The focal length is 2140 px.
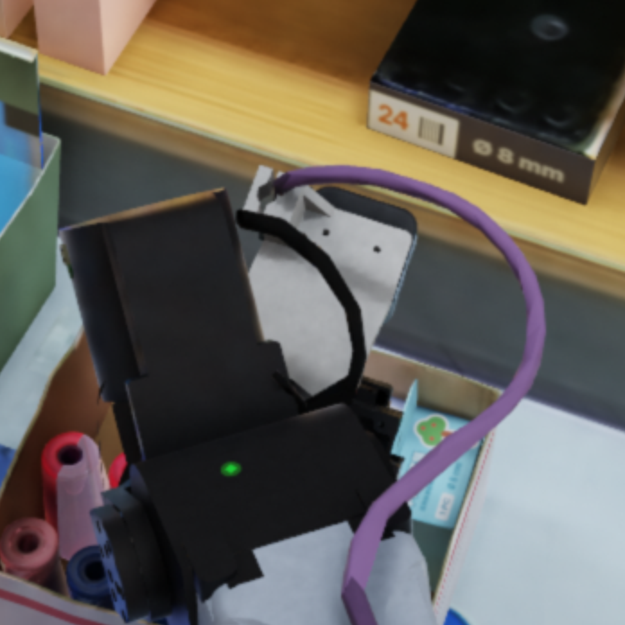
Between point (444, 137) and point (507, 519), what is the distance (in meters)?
0.180

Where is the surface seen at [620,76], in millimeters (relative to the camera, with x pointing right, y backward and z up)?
(135, -926, 103)

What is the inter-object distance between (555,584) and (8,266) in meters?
0.283

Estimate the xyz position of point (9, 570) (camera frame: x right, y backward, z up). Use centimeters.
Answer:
(-12.3, -88.2, -10.4)

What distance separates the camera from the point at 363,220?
78.8 centimetres

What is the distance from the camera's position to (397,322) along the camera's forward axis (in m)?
1.007

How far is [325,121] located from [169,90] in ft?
0.235

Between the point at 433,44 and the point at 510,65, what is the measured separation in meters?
0.036

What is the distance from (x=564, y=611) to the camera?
37.37 inches

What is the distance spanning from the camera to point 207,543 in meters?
0.600

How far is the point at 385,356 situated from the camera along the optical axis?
3.010ft

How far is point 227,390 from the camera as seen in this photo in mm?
673

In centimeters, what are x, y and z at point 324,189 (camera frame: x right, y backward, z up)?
(0.4, -80.0, 4.6)

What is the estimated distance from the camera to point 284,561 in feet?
1.951

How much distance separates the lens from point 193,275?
2.195 ft

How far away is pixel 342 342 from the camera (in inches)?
30.69
